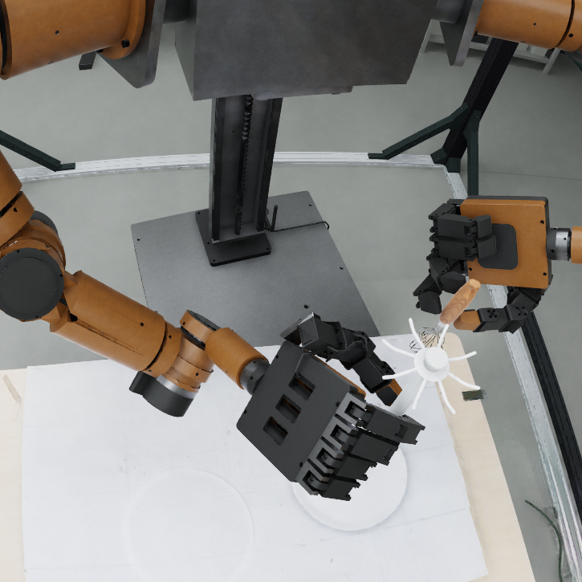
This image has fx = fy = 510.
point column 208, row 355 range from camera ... 0.69 m.
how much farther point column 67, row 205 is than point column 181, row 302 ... 0.65 m.
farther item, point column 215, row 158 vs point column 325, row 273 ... Point column 325, row 273.
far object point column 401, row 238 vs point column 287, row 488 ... Point column 401, row 238.
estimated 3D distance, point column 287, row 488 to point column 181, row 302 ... 0.60 m.
